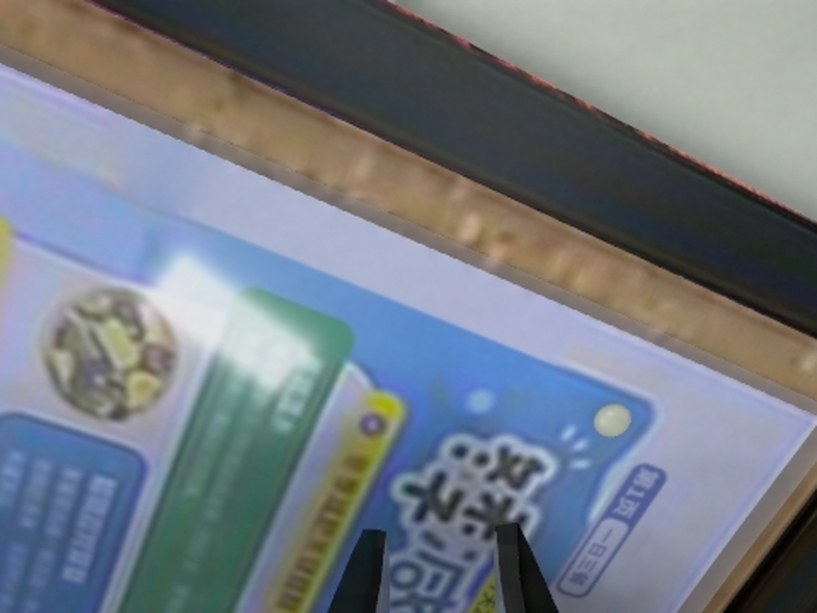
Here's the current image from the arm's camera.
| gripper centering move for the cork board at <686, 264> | 5.7 cm to the right; 5.0 cm up |
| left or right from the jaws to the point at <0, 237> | left |
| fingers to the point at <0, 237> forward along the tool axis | 3.8 cm |
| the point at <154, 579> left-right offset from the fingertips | 8.0 cm to the left |
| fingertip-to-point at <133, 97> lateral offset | 6.5 cm to the left |
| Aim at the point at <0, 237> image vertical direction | up |
